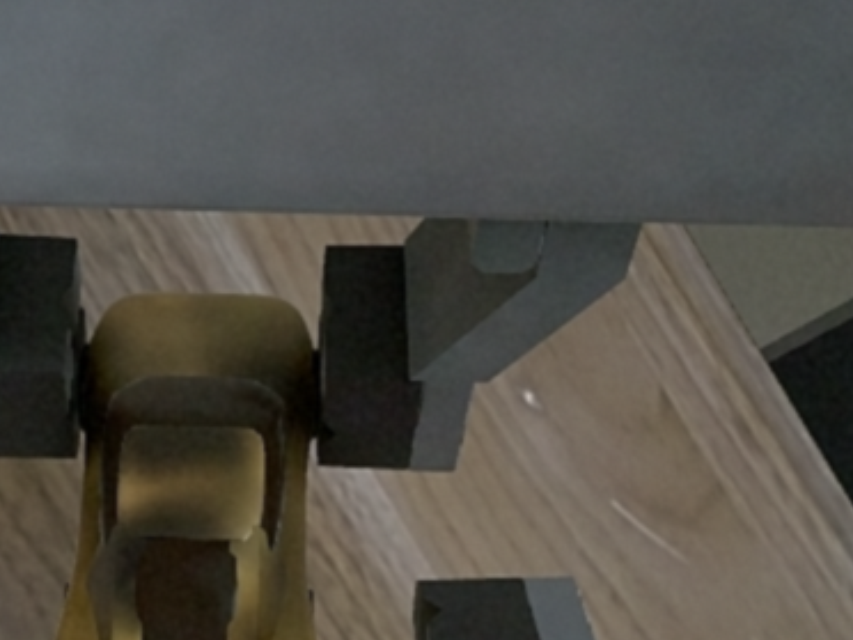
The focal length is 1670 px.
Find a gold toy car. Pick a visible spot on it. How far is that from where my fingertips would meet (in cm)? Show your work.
Where the fingertips would meet: pixel (177, 631), depth ≈ 16.2 cm
Gold toy car: pixel (207, 524), depth ≈ 15.3 cm
Ahead = object depth − fingertip depth = 15.3 − 16.2 = -0.9 cm
Right of the fingertips ≈ 0.3 cm
Down from the fingertips ≈ -1.0 cm
Straight-line distance = √(ahead² + right² + down²) = √((-0.9)² + 0.3² + (-1.0)²) = 1.4 cm
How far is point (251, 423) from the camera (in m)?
0.16
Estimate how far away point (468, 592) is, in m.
0.15
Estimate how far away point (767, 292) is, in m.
1.54
